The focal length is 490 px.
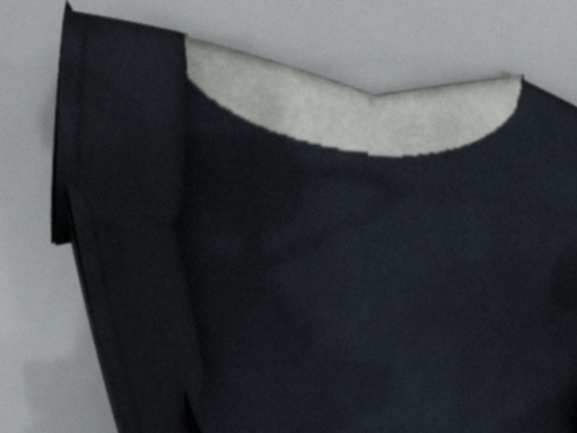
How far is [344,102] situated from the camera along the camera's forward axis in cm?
19.0

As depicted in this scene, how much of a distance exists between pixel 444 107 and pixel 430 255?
0.062m

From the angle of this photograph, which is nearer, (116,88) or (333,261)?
(116,88)

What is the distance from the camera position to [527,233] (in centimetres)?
21.4

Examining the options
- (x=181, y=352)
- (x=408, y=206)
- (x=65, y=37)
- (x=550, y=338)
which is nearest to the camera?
(x=65, y=37)

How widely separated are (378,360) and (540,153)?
0.122 m

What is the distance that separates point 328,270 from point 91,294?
112 millimetres

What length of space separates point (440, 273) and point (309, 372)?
70 millimetres

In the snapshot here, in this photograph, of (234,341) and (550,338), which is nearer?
(234,341)

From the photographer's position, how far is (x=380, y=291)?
19.9cm

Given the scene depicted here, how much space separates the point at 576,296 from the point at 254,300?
6.65 inches

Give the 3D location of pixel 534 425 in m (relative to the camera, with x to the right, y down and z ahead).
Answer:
(0.137, 0.107, 0.224)

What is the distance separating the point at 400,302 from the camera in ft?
0.660

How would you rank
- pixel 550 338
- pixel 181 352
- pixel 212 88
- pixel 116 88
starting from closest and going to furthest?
1. pixel 116 88
2. pixel 181 352
3. pixel 212 88
4. pixel 550 338

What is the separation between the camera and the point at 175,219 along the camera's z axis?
0.577 ft

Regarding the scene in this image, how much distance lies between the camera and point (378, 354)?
20.1cm

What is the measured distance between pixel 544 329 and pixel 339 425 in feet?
0.374

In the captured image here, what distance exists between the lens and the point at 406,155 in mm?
197

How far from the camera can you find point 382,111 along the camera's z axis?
0.194 meters

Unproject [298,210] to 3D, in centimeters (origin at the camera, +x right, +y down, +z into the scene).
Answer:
(0.4, -0.2, 18.9)

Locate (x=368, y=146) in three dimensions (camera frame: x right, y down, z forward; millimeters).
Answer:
(33, -28, 194)

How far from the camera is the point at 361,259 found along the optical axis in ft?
0.643

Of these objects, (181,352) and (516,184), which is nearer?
(181,352)
